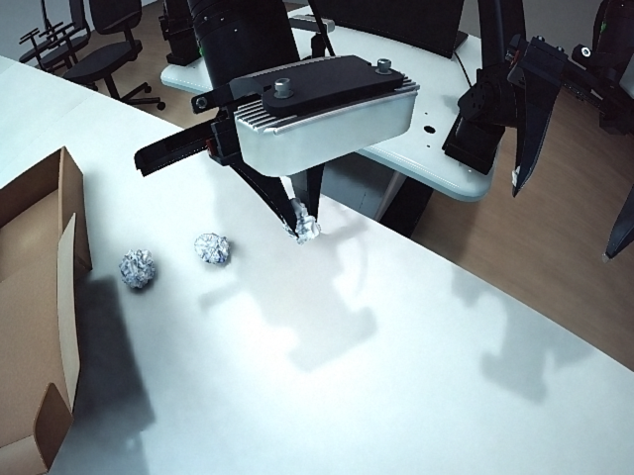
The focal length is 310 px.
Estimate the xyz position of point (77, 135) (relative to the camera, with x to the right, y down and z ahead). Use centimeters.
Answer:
(-43.9, -18.8, 42.2)

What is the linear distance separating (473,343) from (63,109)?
2.794ft

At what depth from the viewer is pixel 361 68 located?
11.2 centimetres

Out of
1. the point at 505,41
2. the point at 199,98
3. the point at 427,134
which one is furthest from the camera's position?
the point at 427,134

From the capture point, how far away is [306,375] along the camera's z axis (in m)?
0.235

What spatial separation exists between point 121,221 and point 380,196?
0.520m

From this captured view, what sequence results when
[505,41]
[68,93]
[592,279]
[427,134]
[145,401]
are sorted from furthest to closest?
[592,279] > [68,93] > [427,134] > [505,41] > [145,401]

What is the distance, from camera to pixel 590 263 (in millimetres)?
1150

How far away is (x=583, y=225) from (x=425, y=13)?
61.32 inches

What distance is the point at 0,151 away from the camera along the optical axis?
0.422m

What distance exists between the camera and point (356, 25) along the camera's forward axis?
0.655 metres

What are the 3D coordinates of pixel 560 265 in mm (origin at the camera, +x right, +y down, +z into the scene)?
(1164, 135, 1144)

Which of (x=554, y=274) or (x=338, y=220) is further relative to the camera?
(x=554, y=274)

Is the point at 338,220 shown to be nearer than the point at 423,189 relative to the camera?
Yes

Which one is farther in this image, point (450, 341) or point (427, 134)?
point (427, 134)

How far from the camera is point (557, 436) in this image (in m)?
0.188

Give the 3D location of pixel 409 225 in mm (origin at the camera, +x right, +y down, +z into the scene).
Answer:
(336, -45, 1081)

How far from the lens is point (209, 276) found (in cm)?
28.3

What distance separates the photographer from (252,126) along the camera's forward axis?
94mm

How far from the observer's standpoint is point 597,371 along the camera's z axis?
8.62 inches

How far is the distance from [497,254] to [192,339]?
128.8 cm

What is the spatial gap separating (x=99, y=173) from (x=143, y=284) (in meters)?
0.222

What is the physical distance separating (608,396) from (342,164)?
0.631 m
